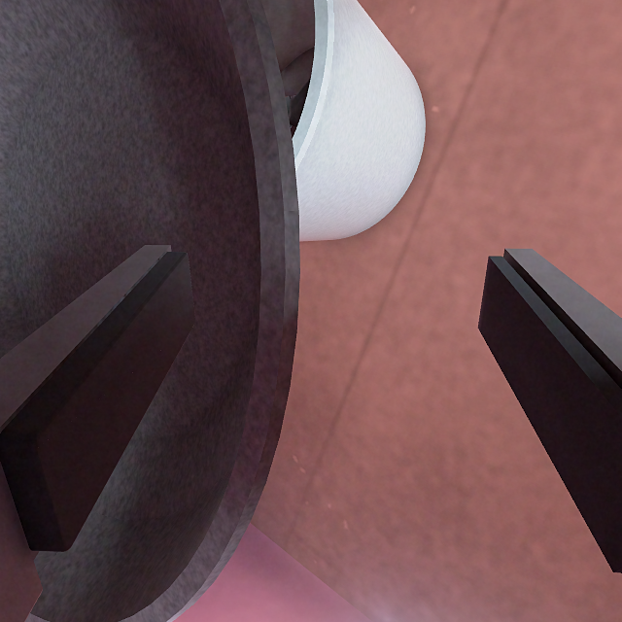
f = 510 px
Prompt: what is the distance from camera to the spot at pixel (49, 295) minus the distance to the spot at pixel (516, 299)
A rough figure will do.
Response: approx. 22 centimeters

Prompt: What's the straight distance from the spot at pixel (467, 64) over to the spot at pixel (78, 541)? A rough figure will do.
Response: approx. 40 centimeters

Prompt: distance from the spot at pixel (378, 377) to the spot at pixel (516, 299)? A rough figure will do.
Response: approx. 39 centimeters

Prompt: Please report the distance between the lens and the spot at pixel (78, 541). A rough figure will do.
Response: approx. 23 centimeters

